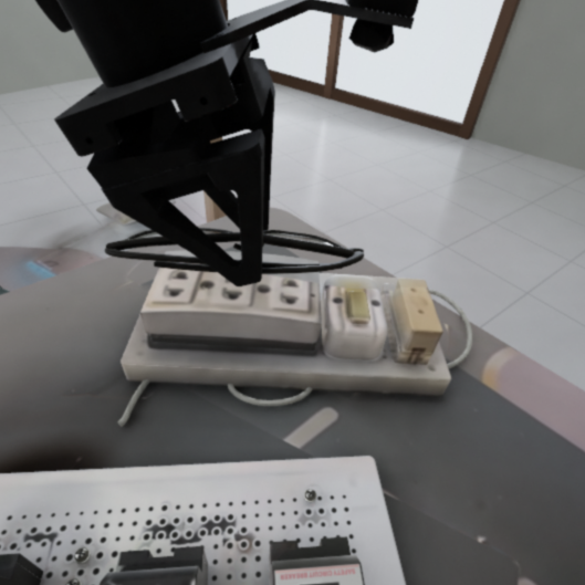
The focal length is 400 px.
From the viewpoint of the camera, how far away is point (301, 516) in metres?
0.17

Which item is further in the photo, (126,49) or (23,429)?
(23,429)

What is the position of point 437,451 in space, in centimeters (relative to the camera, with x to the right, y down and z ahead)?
(8.2, 9.1, 21.9)

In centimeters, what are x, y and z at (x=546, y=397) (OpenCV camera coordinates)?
(16.6, 7.0, 25.4)

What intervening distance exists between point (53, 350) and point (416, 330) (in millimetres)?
228

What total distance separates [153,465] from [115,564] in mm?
52

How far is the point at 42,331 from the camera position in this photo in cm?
27.2

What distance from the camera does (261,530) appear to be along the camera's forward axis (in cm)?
16.9

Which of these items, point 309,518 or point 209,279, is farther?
point 209,279

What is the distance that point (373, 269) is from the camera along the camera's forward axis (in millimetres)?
352

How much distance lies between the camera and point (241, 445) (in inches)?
8.46

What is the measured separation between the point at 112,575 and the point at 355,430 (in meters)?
0.14

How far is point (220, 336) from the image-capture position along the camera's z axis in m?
0.24

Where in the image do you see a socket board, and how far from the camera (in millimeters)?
(188, 306), 233 millimeters

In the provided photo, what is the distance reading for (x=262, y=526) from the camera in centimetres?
17.0

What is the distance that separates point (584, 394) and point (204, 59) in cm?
28.9

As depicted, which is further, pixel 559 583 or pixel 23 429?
pixel 23 429

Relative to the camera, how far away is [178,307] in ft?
0.76
